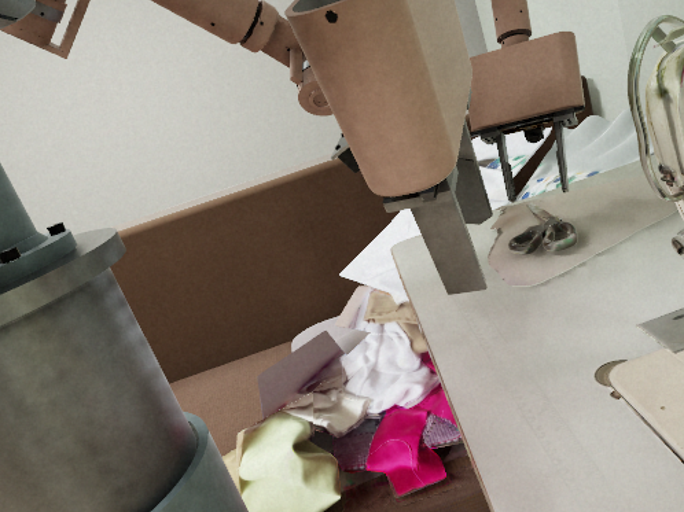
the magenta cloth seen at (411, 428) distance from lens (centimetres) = 102.6
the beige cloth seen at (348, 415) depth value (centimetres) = 113.6
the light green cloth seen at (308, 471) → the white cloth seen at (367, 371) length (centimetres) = 26.5
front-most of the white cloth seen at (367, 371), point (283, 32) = point (283, 32)
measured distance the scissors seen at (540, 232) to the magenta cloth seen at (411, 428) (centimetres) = 47.3
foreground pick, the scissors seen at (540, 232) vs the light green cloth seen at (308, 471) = scissors
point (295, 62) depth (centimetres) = 80.3
